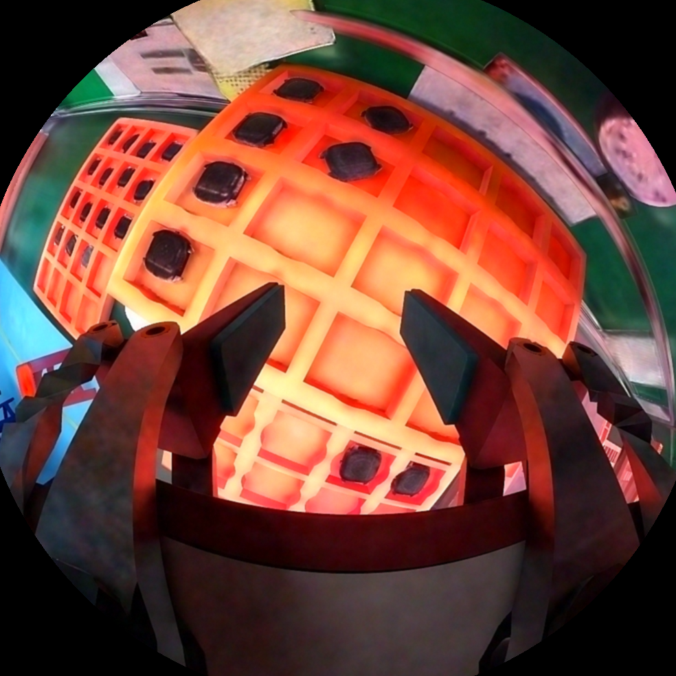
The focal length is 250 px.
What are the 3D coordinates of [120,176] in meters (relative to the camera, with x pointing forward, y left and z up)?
(0.315, 0.472, 0.348)

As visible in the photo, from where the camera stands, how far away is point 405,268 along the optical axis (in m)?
0.209

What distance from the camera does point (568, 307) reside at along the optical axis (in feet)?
0.763

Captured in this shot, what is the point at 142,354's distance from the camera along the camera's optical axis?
0.029 m

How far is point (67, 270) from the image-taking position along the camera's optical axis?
30.2cm

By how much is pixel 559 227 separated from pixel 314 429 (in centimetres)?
40.0

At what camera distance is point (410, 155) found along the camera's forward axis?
0.187 metres

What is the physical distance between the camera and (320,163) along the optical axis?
196 mm

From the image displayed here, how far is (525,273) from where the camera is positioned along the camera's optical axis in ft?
0.749

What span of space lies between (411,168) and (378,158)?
3.8 cm

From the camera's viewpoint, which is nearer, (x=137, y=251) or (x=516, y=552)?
(x=516, y=552)

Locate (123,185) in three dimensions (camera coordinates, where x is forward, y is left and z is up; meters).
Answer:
(0.313, 0.442, 0.311)

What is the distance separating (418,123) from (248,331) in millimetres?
297

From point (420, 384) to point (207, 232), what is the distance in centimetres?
21.4

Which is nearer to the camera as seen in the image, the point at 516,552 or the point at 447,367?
the point at 516,552

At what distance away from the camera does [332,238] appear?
7.88 inches

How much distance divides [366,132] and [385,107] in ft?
0.211

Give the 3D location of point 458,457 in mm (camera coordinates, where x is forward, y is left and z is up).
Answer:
(210, -119, -118)

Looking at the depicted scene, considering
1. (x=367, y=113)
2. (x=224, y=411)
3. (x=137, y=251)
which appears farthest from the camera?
(x=367, y=113)

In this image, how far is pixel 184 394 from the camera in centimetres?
3.8

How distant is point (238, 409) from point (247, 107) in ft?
0.982

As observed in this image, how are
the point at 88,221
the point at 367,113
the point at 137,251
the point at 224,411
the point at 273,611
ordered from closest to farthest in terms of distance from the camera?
the point at 273,611, the point at 224,411, the point at 137,251, the point at 367,113, the point at 88,221

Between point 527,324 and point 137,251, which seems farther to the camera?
point 527,324
